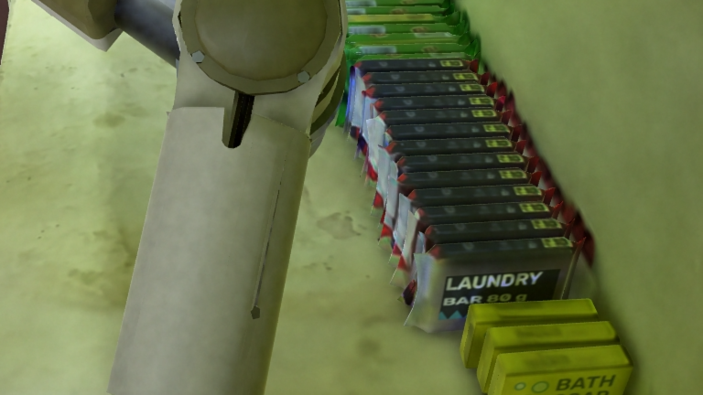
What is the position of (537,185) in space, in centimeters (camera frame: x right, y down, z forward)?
(11.2, -0.7, 57.0)

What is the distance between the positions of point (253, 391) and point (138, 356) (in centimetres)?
3.1

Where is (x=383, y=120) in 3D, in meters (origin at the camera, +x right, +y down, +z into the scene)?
(0.020, -0.049, 0.598)

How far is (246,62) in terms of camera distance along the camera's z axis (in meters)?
0.27

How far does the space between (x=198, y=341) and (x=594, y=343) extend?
0.979ft

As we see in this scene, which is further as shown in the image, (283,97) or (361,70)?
(361,70)

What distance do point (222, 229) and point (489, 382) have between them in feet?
0.93

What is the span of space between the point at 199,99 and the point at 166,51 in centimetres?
5.3

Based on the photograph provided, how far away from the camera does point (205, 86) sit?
0.27 m

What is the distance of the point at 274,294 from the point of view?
25.7cm

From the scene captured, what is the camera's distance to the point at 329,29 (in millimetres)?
275

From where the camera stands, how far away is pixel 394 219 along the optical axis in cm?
56.7

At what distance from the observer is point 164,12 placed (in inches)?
12.09

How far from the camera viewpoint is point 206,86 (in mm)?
269

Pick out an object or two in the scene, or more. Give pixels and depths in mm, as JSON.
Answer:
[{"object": "green soap pack", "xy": [394, 30], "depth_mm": 698}]

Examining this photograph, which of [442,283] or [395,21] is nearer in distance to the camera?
[442,283]

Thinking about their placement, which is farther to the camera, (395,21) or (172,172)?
(395,21)

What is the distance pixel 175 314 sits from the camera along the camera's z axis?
243 mm
